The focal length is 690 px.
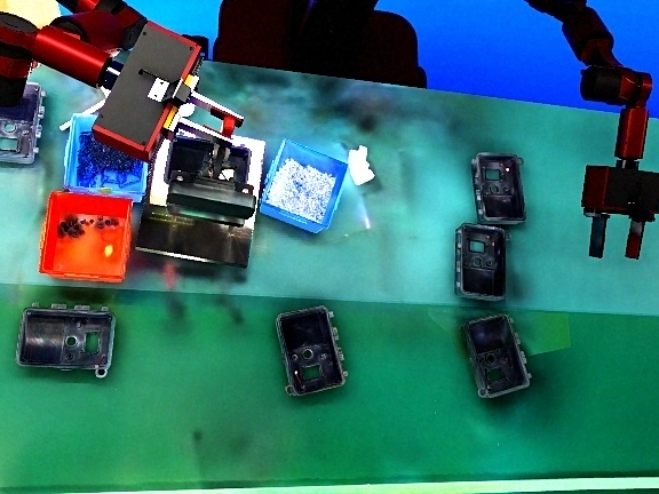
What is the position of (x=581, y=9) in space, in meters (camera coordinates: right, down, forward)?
(0.504, -0.475, 1.389)

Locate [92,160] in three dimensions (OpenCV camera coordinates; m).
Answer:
(-0.407, -0.148, 1.184)

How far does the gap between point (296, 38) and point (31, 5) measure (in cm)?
64.7

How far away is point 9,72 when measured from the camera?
84.5 cm

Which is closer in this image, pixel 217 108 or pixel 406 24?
pixel 217 108

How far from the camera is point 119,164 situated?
1177 mm

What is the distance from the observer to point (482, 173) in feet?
4.506

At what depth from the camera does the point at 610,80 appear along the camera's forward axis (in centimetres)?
117.9

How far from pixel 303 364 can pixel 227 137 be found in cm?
46.7

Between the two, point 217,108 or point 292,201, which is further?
point 292,201

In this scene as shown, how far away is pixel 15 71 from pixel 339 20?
0.960 meters

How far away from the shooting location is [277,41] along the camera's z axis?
1785 mm

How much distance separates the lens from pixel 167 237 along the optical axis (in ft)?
3.822

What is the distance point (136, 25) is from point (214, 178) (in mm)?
342

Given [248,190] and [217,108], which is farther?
[248,190]

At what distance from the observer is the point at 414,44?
1.889m

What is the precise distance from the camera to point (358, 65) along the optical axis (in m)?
1.827
